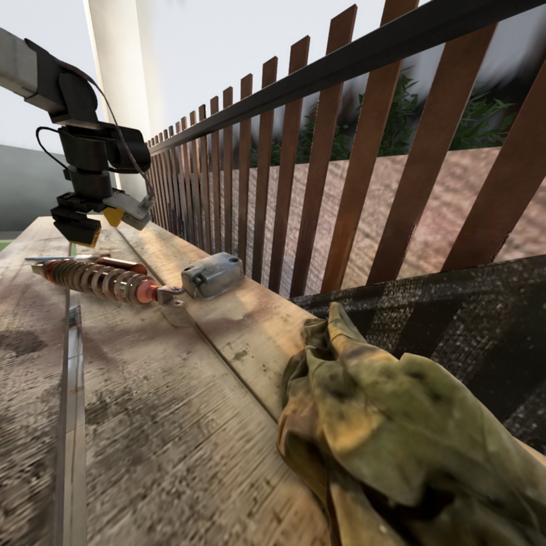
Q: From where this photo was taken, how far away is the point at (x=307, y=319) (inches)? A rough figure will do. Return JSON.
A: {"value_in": 11}
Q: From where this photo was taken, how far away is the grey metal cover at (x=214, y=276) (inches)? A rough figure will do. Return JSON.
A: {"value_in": 14}
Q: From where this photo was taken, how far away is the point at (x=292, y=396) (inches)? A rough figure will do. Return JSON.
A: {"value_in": 7}
